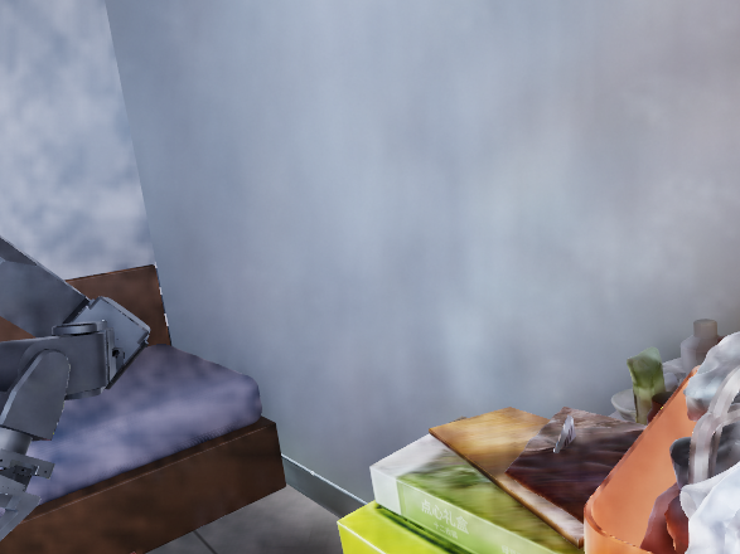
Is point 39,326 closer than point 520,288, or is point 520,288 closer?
point 39,326

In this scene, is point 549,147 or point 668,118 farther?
point 549,147

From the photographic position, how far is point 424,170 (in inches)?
53.13

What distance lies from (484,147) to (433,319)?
45.3 centimetres

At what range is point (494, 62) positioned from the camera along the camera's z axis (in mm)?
1129

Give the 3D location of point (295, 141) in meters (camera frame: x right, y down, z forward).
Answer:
(-0.230, -0.422, 1.781)

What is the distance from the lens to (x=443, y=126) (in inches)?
50.14

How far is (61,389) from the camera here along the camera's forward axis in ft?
1.82

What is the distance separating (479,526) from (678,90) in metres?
0.75

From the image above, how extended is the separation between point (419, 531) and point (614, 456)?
0.18 meters

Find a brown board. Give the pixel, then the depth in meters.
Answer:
(473,441), 0.557 meters

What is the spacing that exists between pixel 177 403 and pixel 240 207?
2.494ft

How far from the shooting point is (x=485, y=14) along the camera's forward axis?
1.12m

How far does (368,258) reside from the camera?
1596mm

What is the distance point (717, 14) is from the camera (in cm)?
80.7

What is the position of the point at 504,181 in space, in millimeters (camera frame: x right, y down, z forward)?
(278, -196, 1167)

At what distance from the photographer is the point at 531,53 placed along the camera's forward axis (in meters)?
1.06

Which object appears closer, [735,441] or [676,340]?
[735,441]
